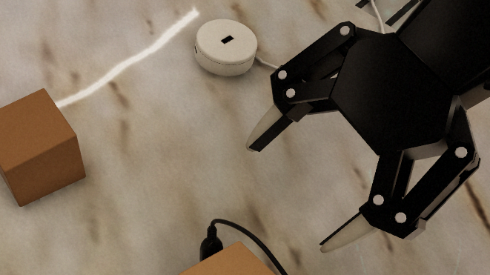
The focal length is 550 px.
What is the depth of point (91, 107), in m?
0.487
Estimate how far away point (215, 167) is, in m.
0.464
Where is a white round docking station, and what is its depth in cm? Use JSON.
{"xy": [217, 40], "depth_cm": 52.4}
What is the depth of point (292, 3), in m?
0.609
